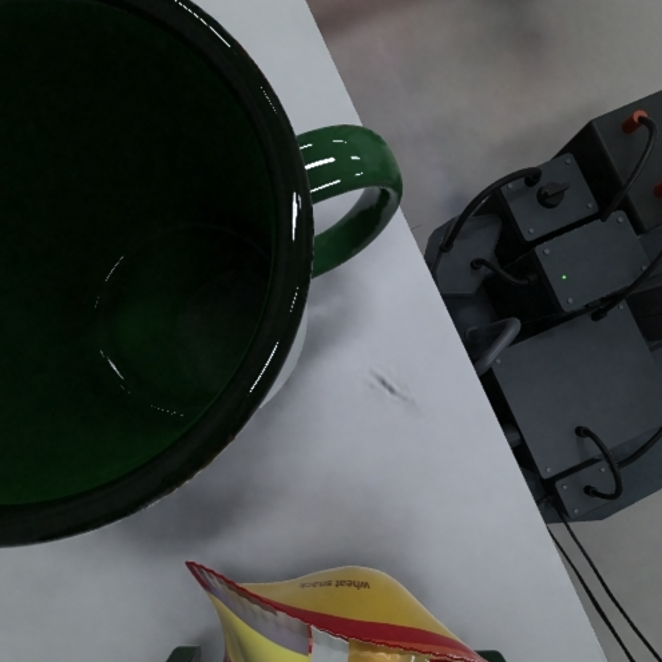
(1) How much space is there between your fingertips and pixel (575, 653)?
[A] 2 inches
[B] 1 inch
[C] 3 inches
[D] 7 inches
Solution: C
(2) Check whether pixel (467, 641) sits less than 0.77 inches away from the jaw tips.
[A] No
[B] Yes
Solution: A
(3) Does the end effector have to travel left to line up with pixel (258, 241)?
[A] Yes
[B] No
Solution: A
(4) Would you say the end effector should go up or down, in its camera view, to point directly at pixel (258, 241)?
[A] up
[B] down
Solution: A
